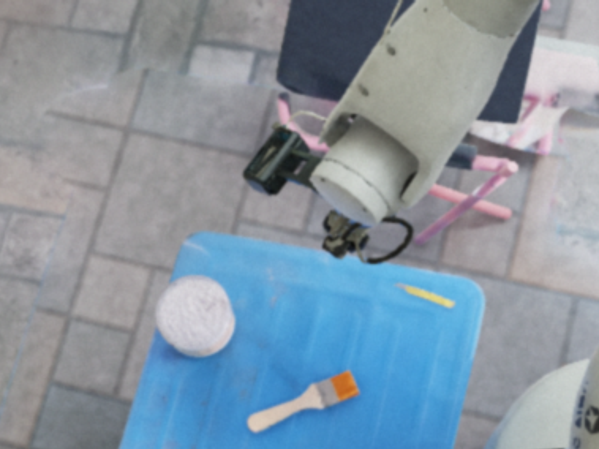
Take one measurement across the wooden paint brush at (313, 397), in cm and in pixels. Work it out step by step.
True size ≈ 13.9 cm
Opposite edges: (246, 423), (355, 382)
Apparent size = √((355 − 246)² + (423 − 382)²) = 116 px
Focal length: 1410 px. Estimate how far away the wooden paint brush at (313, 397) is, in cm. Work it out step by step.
Depth = focal length × true size ÷ apparent size = 1410 × 13.9 ÷ 116 = 169.0 cm
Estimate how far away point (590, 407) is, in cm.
108.6
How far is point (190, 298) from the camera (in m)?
1.674
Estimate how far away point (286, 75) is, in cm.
208.2
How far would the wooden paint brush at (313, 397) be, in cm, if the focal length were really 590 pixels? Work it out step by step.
Depth = focal length × true size ÷ apparent size = 590 × 13.9 ÷ 116 = 70.7 cm
